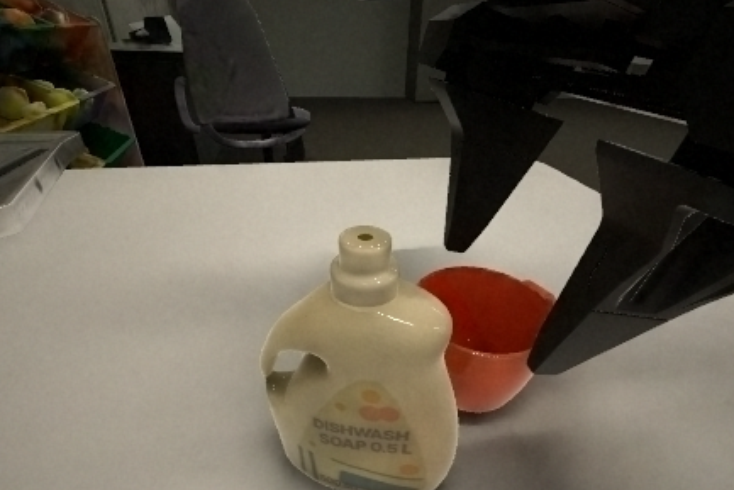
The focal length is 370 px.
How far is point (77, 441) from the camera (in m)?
0.141
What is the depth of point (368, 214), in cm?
32.1
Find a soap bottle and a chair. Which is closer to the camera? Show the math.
Soap bottle: pixel (336, 424), depth ≈ 10.9 cm
Chair: pixel (251, 75), depth ≈ 146.4 cm
Compare the depths: 10.9 < 146.4
Closer to the camera: soap bottle
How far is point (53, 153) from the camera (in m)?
0.361
